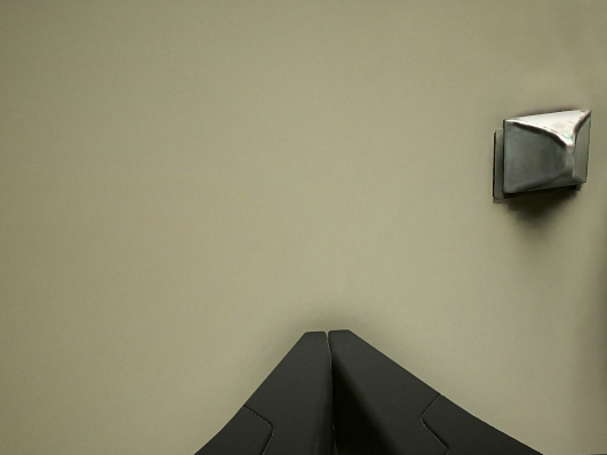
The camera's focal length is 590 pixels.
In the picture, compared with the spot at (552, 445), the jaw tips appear higher.
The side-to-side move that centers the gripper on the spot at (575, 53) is 4.1 cm to the right.
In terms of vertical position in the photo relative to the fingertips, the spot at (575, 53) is further up.
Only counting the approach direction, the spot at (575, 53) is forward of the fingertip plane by 0.5 cm.
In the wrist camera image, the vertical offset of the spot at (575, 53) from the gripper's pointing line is 5.4 cm up.
